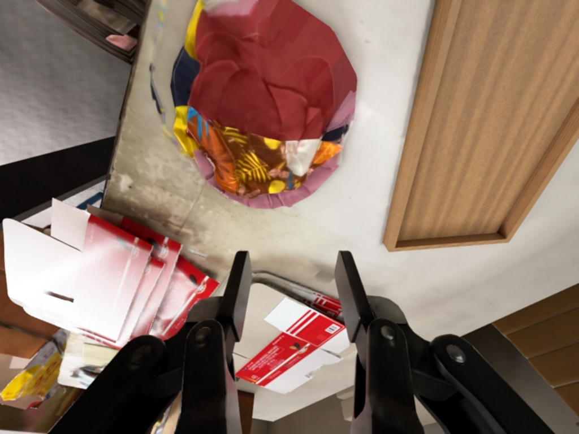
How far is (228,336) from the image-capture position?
7.4 centimetres

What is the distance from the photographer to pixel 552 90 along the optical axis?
8.56 inches

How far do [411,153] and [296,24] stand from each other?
0.18 metres

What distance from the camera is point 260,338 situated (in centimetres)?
41.9

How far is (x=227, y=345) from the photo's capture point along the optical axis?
7.3 centimetres

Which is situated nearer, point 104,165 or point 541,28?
point 541,28

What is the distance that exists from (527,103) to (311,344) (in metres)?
0.50

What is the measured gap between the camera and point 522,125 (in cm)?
23.6

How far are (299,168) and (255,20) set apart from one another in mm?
144

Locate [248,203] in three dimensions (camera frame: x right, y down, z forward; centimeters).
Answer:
(-5.9, -2.0, 28.4)

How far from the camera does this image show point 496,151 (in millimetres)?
252

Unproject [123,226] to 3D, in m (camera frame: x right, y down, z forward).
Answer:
(-0.243, 0.014, 0.289)

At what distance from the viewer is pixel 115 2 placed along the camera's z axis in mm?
344

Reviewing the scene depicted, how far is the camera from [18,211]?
48.0 centimetres

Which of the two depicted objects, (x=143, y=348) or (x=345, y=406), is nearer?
(x=143, y=348)

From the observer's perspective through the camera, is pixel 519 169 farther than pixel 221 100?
Yes

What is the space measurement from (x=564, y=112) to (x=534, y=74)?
0.231 ft
